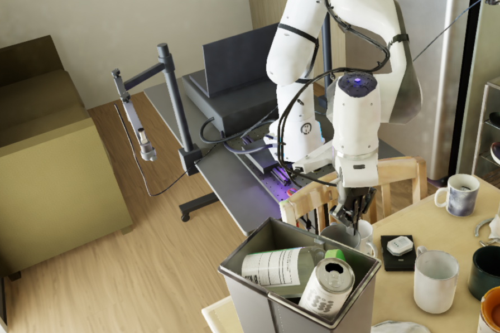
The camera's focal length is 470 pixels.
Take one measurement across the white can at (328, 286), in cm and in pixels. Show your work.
Actual size: about 8.8 cm
Opposite edges: (315, 313), (342, 260)
Size in pixels = sqrt((342 - 315)^2 + (313 - 260)^2) = 59 px
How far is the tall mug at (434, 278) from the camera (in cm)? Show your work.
Actual size: about 13.9 cm
Opposite edges: (430, 312), (439, 250)
Size in pixels = sqrt((439 - 430)^2 + (312 - 250)^2) = 63 px
Distance = focal length * actual size / size in pixels = 470 * 13.9 / 63 = 103.7 cm
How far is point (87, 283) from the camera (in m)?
2.362
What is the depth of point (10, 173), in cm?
215.2
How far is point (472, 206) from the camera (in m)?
1.260
